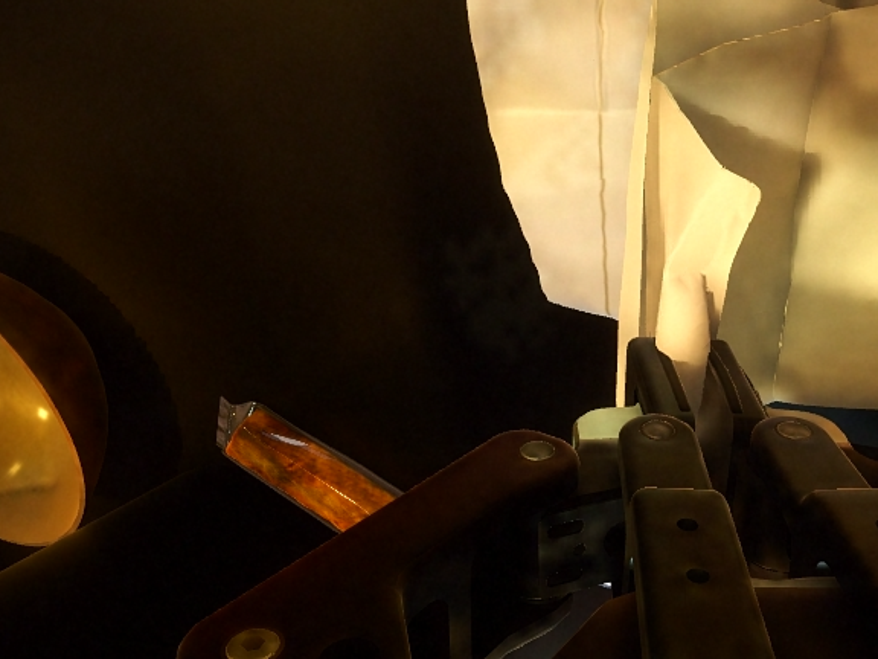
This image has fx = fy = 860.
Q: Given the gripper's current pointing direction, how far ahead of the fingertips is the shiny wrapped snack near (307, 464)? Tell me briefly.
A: Around 7.5 in to go.
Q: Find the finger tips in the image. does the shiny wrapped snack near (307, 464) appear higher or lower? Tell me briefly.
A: In the image, the shiny wrapped snack near (307, 464) appears lower than the finger tips.
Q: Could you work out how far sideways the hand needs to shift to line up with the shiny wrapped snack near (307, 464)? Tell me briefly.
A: Best guess: 5.2 in to the left.
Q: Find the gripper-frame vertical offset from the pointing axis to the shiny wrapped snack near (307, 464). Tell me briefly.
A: 5.2 in down.
